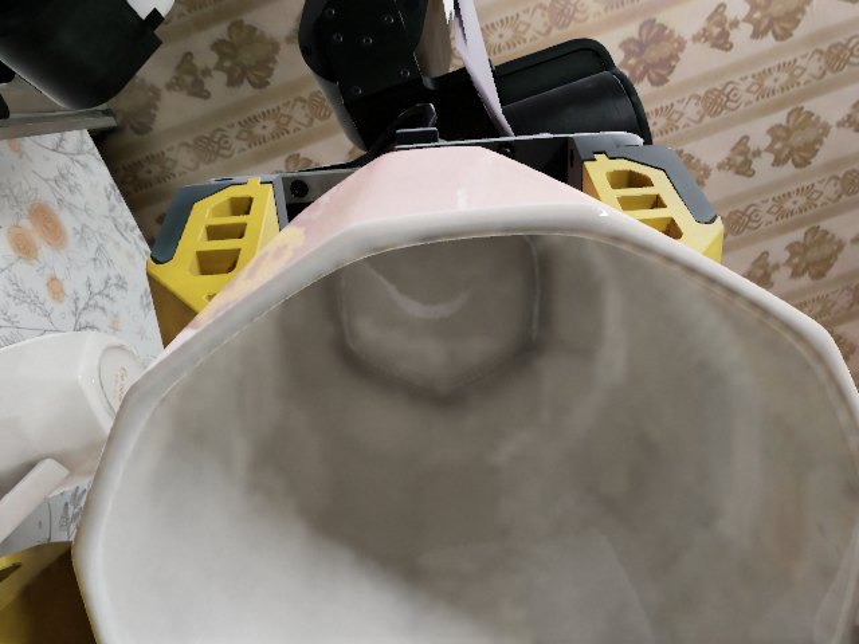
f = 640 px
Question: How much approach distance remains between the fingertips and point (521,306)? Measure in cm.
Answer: Estimated 7.5 cm.

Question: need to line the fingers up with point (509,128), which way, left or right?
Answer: Hmm, right.

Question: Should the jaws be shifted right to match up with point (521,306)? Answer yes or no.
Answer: yes

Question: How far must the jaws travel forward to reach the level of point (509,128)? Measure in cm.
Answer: Around 19.3 cm to go.

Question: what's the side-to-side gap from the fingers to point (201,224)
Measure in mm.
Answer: 51 mm left to line up with point (201,224).

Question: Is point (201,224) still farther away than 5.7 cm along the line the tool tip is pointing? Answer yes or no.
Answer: yes

